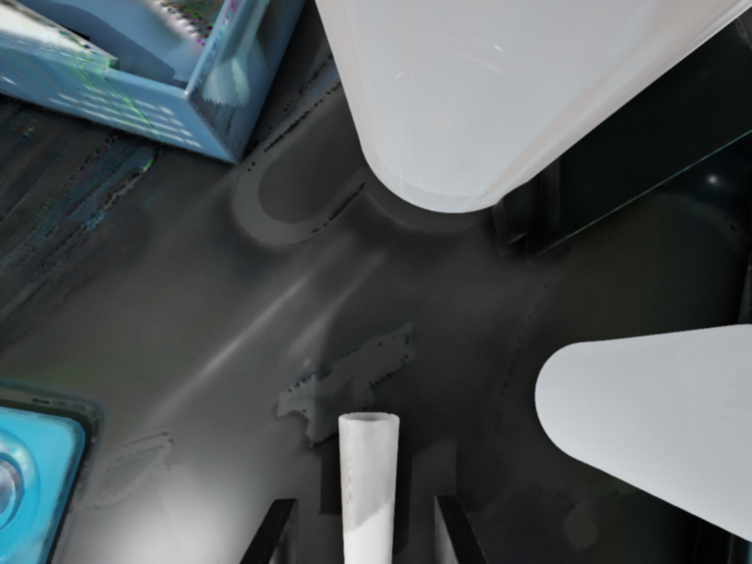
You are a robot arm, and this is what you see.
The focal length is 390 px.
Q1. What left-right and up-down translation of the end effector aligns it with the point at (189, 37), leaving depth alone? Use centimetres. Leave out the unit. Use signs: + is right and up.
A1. [-5.6, 14.4]

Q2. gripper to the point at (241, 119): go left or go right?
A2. left

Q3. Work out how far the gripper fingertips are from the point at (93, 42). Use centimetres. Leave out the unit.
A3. 16.7

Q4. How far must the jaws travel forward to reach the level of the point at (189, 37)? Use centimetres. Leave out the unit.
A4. 0.7

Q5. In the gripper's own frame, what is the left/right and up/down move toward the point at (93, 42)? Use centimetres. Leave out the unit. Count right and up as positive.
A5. [-8.6, 14.3]

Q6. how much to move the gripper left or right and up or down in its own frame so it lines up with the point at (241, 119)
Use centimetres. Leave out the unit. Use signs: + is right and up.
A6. [-4.2, 12.2]

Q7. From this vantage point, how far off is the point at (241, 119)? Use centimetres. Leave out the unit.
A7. 12.9

